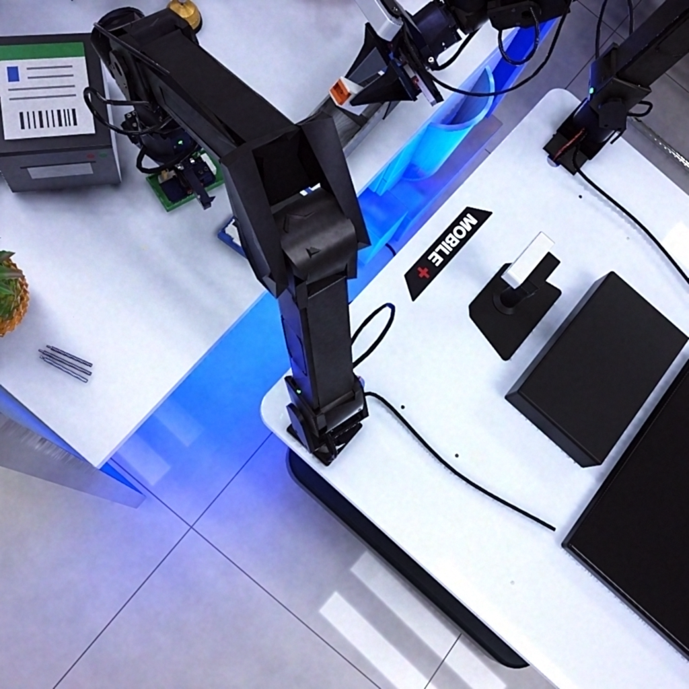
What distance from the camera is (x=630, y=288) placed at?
3.121 ft

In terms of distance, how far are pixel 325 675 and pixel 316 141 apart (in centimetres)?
129.0

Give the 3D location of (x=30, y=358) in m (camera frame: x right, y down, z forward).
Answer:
(-0.367, 0.016, 0.824)

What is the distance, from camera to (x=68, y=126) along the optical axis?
2.624ft

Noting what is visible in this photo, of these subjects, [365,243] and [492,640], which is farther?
[492,640]

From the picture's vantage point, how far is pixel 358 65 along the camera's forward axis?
0.875 metres

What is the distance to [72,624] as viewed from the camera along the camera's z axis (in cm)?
141.3

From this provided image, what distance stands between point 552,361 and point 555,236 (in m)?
0.207

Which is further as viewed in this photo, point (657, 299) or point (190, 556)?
point (190, 556)

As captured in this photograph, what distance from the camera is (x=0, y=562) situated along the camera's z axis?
141.6 centimetres

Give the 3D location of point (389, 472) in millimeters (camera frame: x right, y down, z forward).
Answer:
(55, 159, 873)

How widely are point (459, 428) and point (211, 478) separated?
78.9 cm

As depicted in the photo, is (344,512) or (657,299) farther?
(344,512)

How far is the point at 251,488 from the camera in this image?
5.073 feet

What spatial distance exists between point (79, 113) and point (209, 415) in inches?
34.31

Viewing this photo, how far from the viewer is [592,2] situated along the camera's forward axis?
2082 mm

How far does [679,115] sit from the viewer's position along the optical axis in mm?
2037
